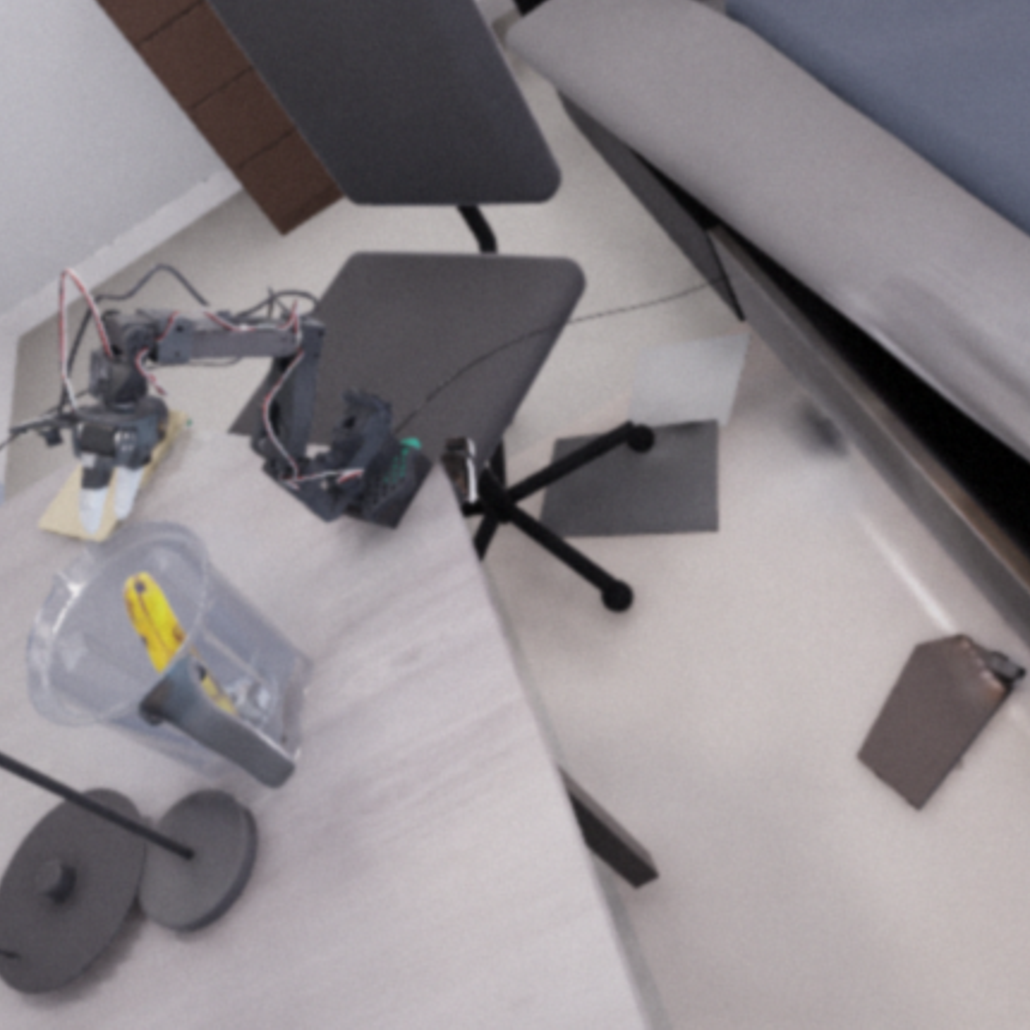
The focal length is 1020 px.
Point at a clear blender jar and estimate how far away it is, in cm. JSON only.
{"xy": [77, 674], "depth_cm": 86.3}
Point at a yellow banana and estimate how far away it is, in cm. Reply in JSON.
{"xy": [164, 633], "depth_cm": 89.8}
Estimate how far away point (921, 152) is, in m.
1.515
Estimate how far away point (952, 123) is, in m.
1.480
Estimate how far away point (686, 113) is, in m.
1.865
